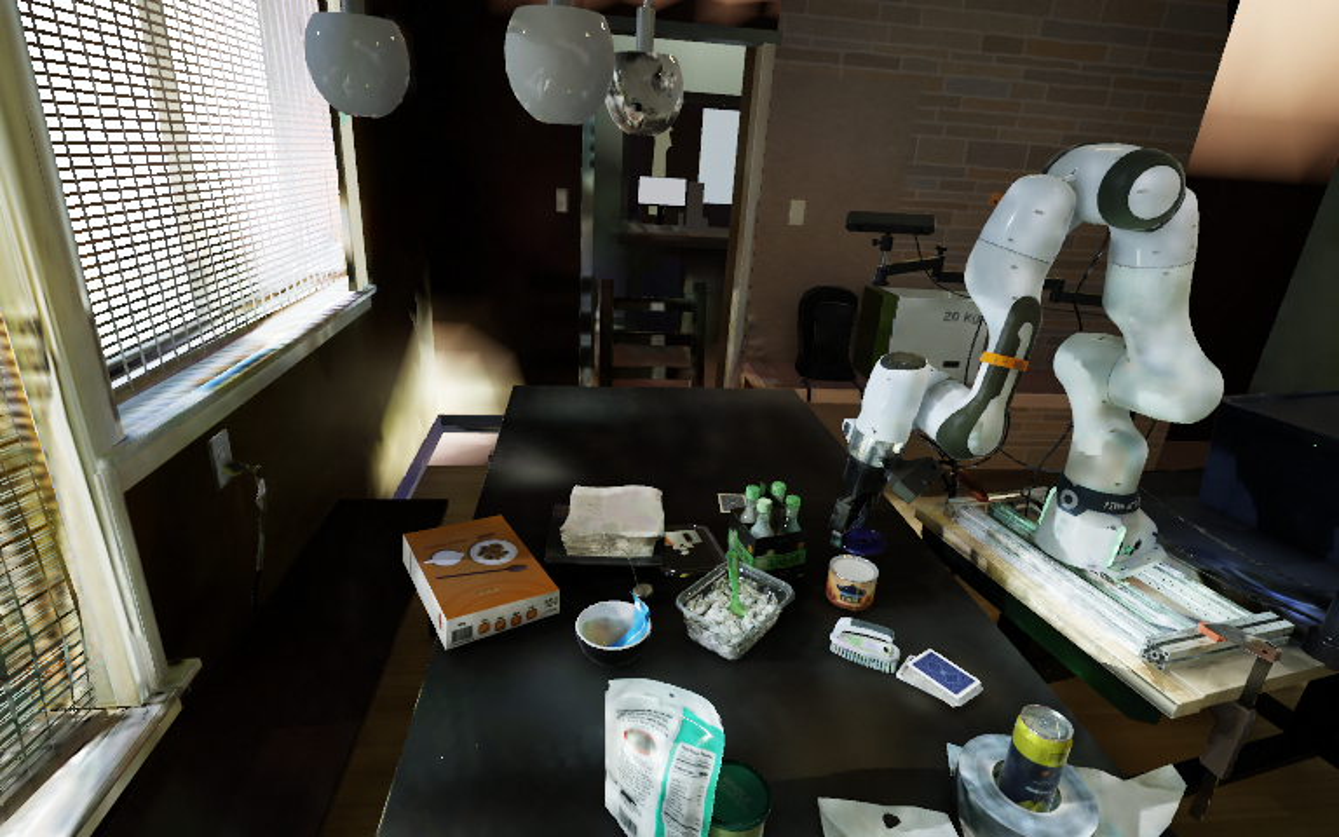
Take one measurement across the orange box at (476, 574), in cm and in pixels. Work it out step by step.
True span: about 20.0 cm
Edge pixels: (418, 594), (532, 556)
Span in the image = sqrt((532 - 418)^2 + (594 - 556)^2) = 120 px
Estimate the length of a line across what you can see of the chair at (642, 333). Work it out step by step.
True span: about 40.2 cm
Edge pixels: (599, 332), (705, 335)
Span in the image = sqrt((705 - 599)^2 + (335 - 332)^2) = 106 px
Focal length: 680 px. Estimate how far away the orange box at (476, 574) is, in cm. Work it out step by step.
Depth = focal length * true span / span in the image = 680 * 20.0 / 120 = 113.3 cm
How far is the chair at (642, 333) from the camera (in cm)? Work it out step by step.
Depth = focal length * true span / span in the image = 680 * 40.2 / 106 = 257.9 cm
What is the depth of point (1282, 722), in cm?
184.9
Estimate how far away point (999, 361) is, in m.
0.985
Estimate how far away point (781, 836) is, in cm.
79.6
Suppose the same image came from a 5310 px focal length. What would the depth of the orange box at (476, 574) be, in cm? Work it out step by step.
Depth = focal length * true span / span in the image = 5310 * 20.0 / 120 = 885.0 cm
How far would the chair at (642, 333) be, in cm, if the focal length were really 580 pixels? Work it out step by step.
Depth = focal length * true span / span in the image = 580 * 40.2 / 106 = 220.0 cm
